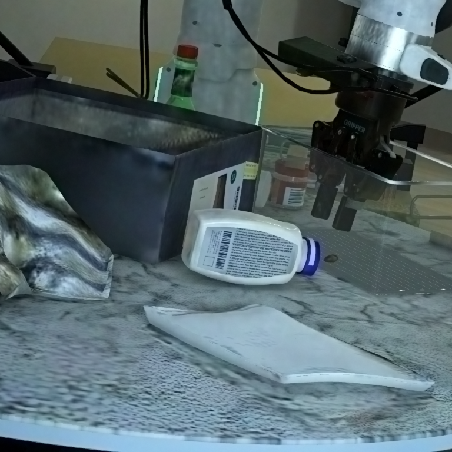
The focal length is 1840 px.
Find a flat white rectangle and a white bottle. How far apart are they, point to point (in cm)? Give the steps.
Flat white rectangle: pixel (257, 351), depth: about 162.4 cm
White bottle: pixel (205, 248), depth: about 185.4 cm
Gap in the image plane: about 10.6 cm
Depth gap = 185.4 - 162.4 = 23.0 cm
Straight-line distance = sqrt(gap in the image plane^2 + depth gap^2) = sqrt(10.6^2 + 23.0^2) = 25.3 cm
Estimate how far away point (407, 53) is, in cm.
194.9
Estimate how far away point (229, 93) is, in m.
2.54
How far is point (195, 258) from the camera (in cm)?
185.5
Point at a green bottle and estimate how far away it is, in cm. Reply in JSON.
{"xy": [186, 70], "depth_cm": 221.1}
